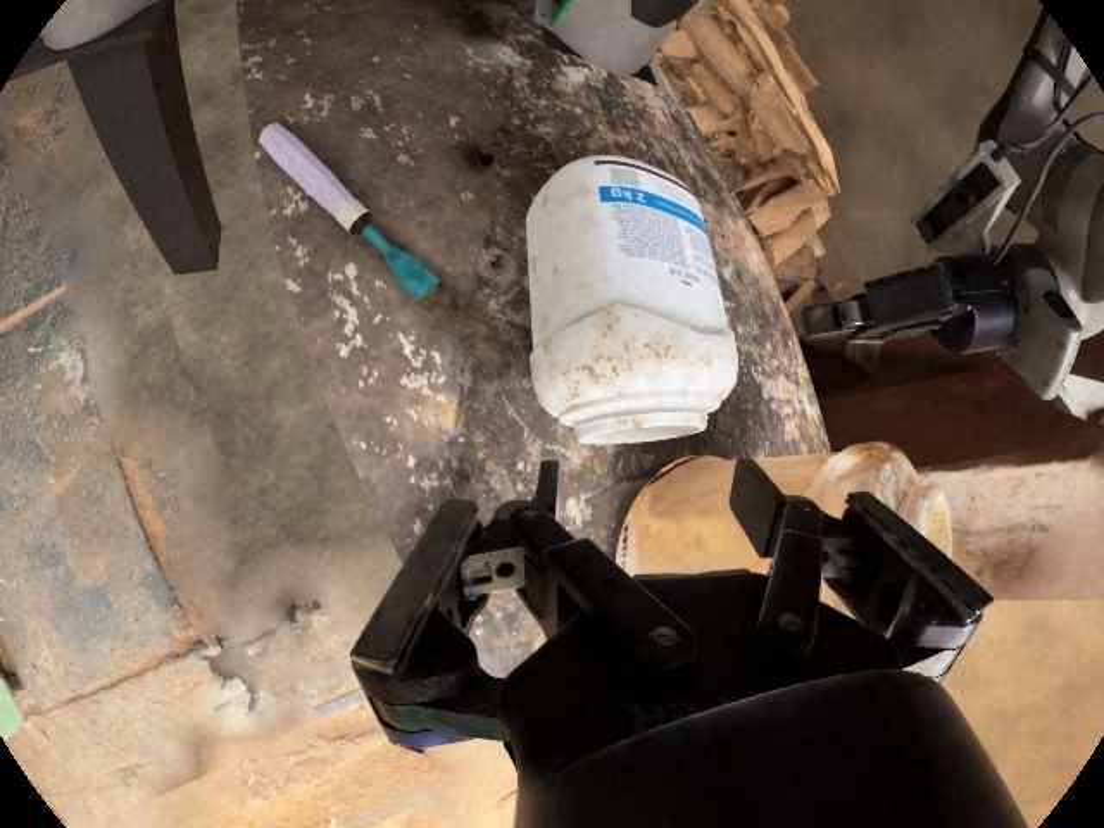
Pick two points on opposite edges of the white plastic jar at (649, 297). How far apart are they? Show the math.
True size ≈ 12.1 cm
Opposite edges: (529, 301), (720, 296)
Size in the image = √((720 - 529)² + (301 - 296)²) = 191 px
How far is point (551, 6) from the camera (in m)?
0.389
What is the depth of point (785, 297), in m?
1.097
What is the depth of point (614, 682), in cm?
6.7
